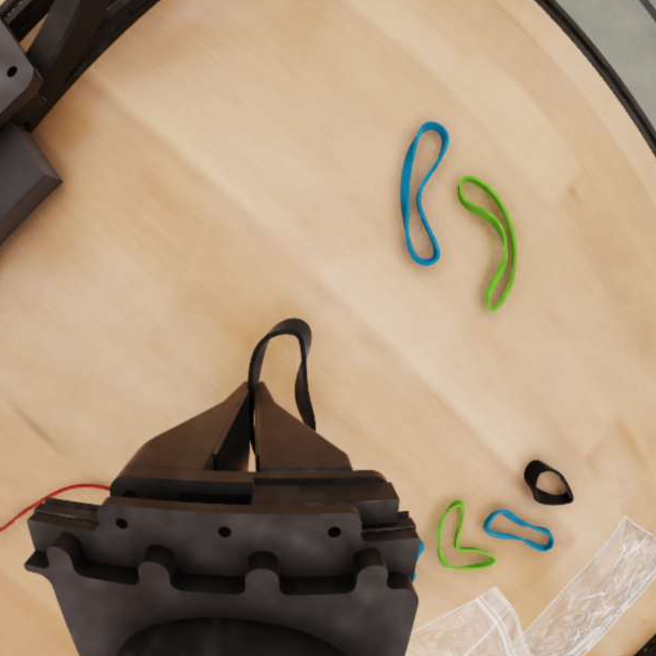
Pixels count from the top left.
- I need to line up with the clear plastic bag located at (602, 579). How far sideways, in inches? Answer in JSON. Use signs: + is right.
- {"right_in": 11.2}
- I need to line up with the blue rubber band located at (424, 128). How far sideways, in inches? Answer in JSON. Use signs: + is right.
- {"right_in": 3.3}
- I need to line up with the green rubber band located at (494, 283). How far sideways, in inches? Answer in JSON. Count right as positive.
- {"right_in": 4.9}
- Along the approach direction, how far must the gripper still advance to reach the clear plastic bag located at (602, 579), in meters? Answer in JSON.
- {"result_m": 0.050}
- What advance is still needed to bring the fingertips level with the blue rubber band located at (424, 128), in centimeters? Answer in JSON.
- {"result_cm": 4.4}
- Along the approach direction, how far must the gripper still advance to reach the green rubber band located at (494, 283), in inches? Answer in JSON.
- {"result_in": 1.8}
